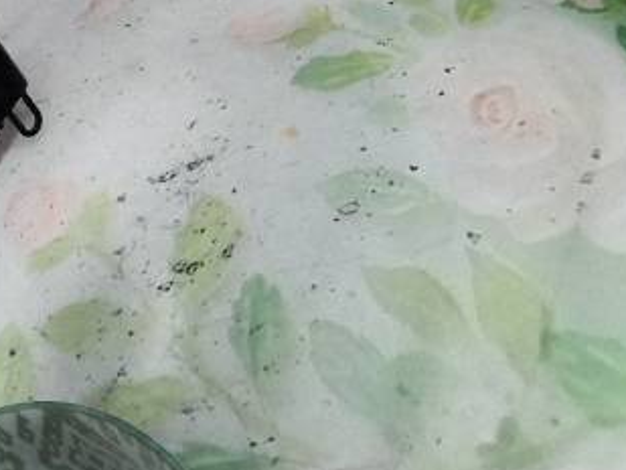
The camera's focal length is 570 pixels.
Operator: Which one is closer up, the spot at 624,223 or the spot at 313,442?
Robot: The spot at 313,442 is nearer.
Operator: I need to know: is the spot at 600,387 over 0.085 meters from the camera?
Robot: yes
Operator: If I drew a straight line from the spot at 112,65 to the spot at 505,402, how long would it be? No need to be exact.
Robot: ~0.27 meters
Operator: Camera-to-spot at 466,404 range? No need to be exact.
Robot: About 0.18 meters from the camera.
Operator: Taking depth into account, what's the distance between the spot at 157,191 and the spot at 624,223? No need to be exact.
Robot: The distance is about 0.20 meters.
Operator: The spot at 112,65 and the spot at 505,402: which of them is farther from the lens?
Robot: The spot at 112,65.
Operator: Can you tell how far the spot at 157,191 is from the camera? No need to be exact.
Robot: Depth: 0.25 meters.
